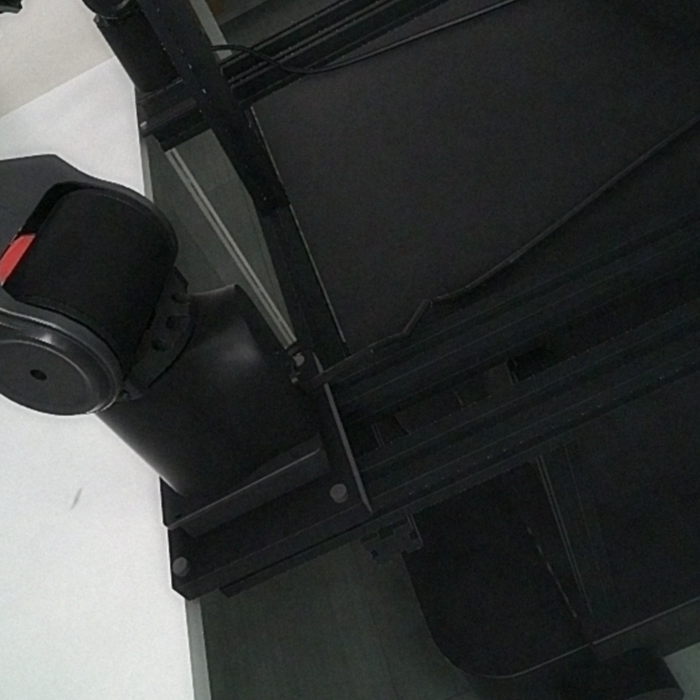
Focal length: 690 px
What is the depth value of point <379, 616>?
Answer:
The camera is 1121 millimetres from point <379, 616>.
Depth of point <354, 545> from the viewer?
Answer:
I'd estimate 1221 millimetres.
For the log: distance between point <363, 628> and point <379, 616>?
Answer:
My estimate is 32 millimetres.
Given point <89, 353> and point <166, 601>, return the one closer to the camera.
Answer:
point <89, 353>
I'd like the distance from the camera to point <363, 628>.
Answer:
Point <363, 628> sits about 1117 millimetres away.
